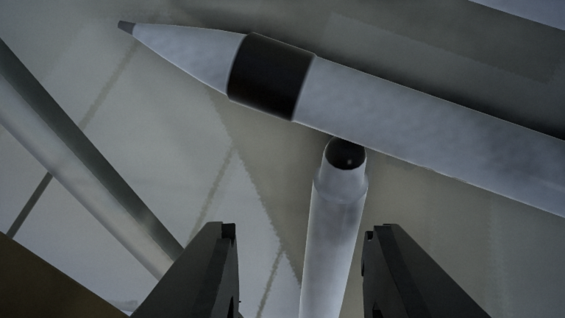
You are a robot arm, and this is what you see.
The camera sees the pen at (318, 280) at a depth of 0.12 meters.
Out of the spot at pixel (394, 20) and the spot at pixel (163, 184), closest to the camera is the spot at pixel (394, 20).
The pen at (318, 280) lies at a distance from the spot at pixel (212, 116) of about 0.04 meters.
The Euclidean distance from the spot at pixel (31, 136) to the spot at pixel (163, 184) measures 0.03 meters.
